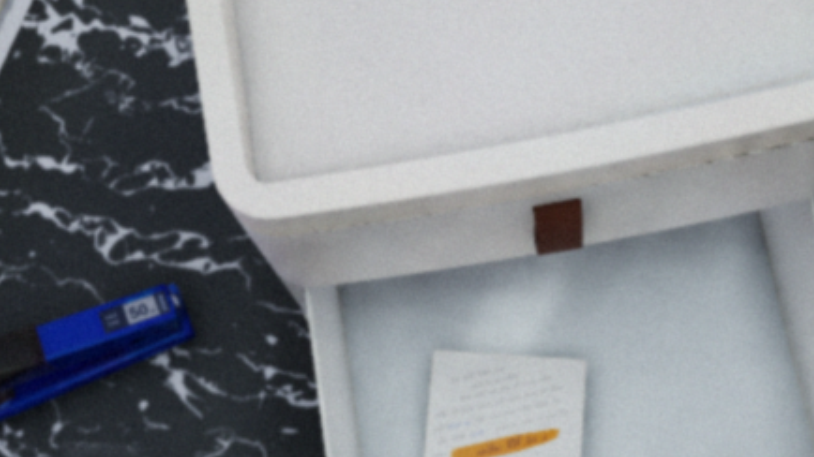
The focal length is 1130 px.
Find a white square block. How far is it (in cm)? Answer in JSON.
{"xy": [503, 409], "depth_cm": 57.4}
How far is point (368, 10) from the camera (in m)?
0.48
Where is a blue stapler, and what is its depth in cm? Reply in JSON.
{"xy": [72, 362], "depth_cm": 69.7}
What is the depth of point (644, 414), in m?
0.57
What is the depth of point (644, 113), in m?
0.45
